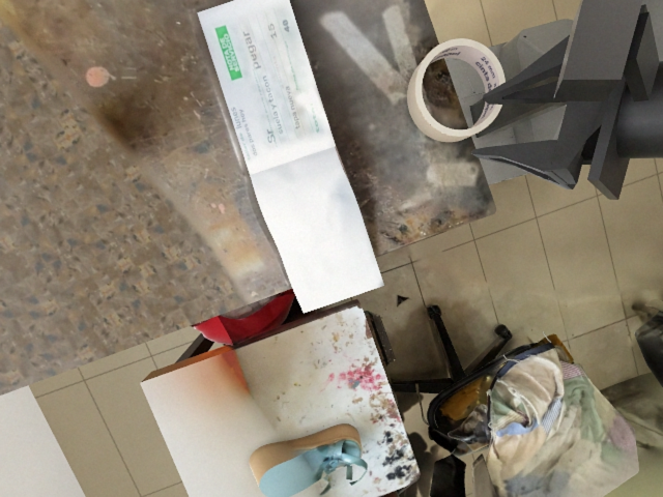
From the camera's viewpoint, the farther of the wedge sandal seen at column 277, row 471 and point column 484, row 204 is the wedge sandal seen at column 277, row 471.
From the camera's viewpoint, the farther of point column 403, row 447 and the open white receipt book seen at column 309, row 211 is point column 403, row 447.
From the camera's viewpoint, the farther of point column 384, row 317 and point column 26, row 156 is point column 384, row 317.
From the camera's viewpoint, the farther of point column 615, row 29 and point column 290, row 166 is point column 290, row 166.
The actual distance between the wedge sandal seen at column 277, row 471 and the open white receipt book seen at column 309, row 211 is close to 0.61 m.
The straight-line distance between point column 615, row 29 and point column 384, row 317 is 1.48 m.
The estimated depth of point column 559, row 302 from the camera is 1.62 m.
From point column 290, row 166 to point column 484, row 204 it is 0.22 m.
